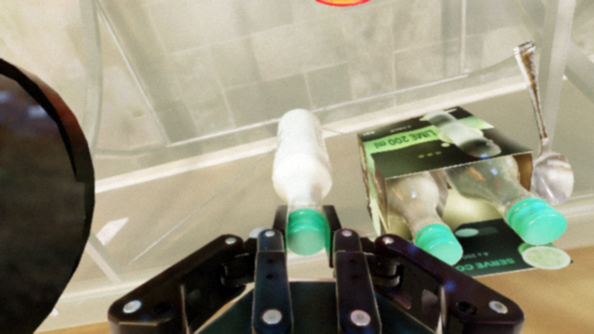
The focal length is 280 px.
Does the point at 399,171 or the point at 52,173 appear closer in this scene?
the point at 52,173

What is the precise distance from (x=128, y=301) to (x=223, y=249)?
0.133ft

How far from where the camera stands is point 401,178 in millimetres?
228

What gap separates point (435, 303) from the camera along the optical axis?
0.119 metres

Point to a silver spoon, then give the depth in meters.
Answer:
(553, 173), 0.335 meters

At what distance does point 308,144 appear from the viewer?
0.227 meters

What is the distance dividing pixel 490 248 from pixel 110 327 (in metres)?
0.235

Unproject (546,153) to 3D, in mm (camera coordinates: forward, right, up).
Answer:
(324, 283, 15)

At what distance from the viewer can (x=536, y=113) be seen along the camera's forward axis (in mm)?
298

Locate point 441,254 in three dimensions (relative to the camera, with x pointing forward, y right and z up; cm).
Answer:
(18.2, 9.2, -5.6)

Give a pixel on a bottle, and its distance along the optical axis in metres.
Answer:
[303, 139], 0.233 metres

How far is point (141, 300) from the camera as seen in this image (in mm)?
94

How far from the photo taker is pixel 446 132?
262mm

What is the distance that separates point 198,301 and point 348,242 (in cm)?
6.8

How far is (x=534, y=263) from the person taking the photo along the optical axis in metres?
0.192

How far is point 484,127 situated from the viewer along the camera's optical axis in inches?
9.92

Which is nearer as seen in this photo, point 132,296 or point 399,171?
point 132,296

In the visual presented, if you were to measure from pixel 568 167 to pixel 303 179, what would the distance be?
32.9cm

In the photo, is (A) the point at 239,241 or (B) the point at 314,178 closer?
(A) the point at 239,241
